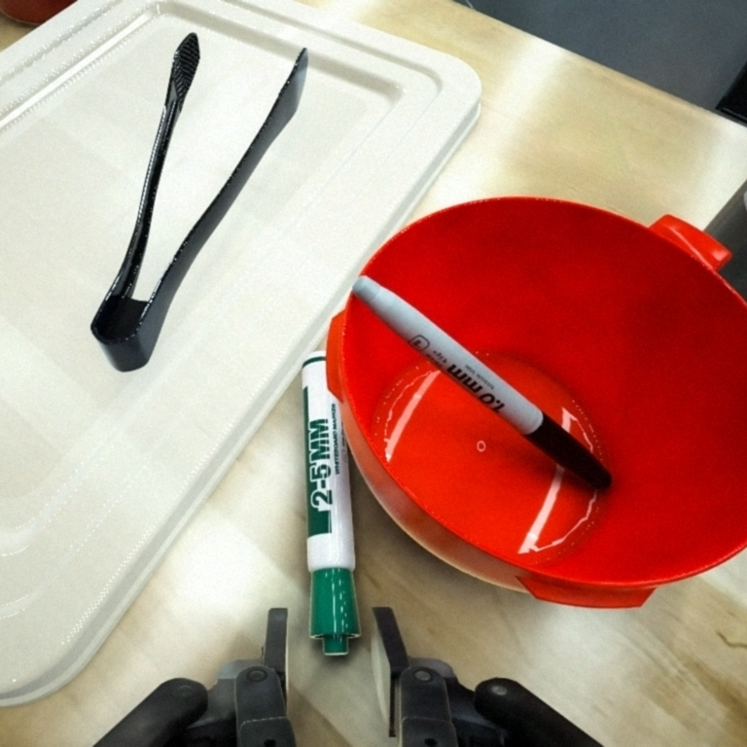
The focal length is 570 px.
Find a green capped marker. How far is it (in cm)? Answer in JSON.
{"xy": [325, 480], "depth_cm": 22.2}
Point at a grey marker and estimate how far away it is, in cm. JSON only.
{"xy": [475, 380], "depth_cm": 19.8}
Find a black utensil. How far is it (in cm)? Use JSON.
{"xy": [126, 320], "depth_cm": 25.3}
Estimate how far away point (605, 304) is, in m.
0.23
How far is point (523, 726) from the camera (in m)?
0.14
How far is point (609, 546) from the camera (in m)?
0.21
